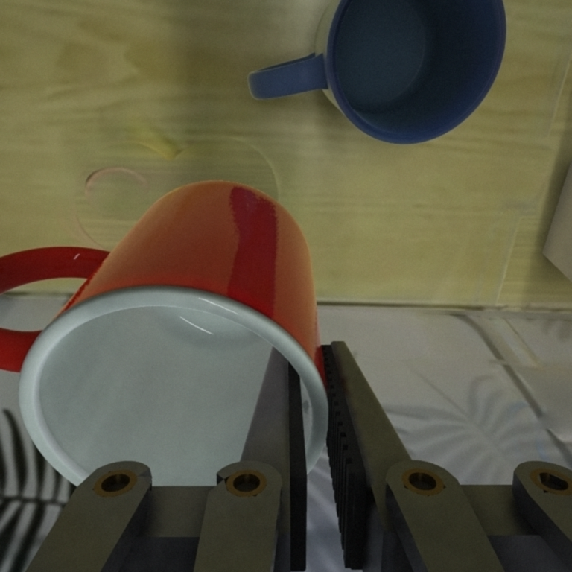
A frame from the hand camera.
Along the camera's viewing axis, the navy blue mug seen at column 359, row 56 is 276mm out.
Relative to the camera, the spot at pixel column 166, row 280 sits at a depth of 100mm.
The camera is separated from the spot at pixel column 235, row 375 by 186mm.
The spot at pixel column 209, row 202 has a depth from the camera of 152mm.
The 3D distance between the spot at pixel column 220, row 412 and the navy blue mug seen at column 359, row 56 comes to 232mm.
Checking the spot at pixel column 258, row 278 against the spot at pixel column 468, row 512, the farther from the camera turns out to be the spot at pixel column 258, row 278.
